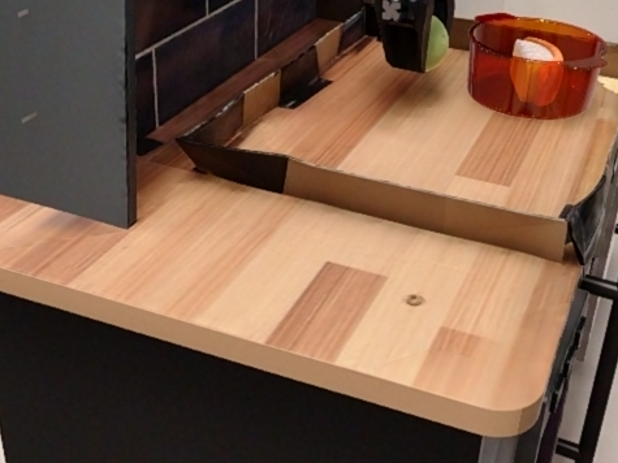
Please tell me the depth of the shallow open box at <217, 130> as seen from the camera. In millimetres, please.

486 mm

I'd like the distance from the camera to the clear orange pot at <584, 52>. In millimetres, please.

580 mm

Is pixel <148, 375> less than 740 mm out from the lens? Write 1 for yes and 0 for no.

1

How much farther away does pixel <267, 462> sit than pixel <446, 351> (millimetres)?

84 mm

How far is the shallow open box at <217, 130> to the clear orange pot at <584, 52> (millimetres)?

251 mm

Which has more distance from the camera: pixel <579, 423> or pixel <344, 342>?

pixel <579, 423>

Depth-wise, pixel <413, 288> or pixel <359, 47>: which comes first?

pixel <413, 288>

